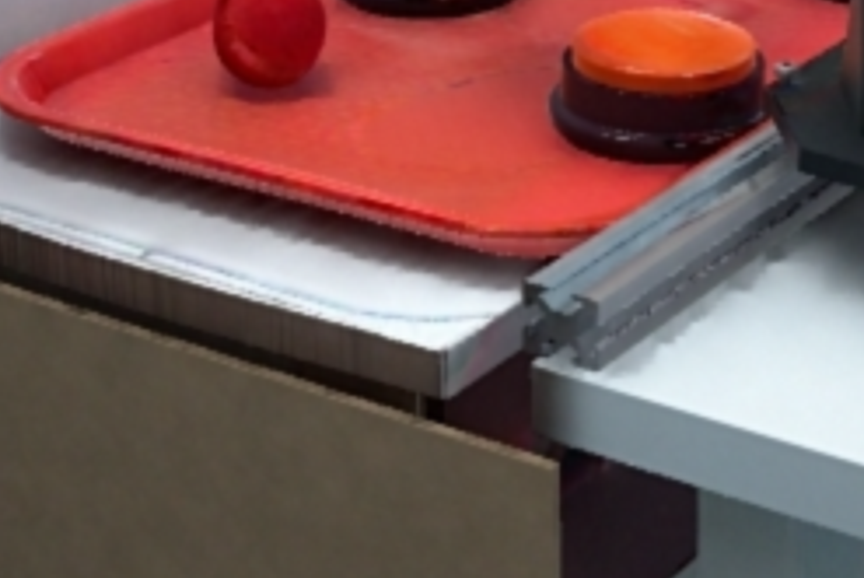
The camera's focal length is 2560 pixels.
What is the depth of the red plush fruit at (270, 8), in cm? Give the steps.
True span ≈ 4.3 cm
Opposite edges: (213, 8), (324, 8)
Apparent span = 324 − 213 = 111 px
Depth = focal length × true span ÷ apparent span = 2560 × 4.3 ÷ 111 = 99.2 cm
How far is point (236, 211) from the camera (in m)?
0.922
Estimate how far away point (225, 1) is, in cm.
101.1
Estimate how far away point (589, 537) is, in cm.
93.1
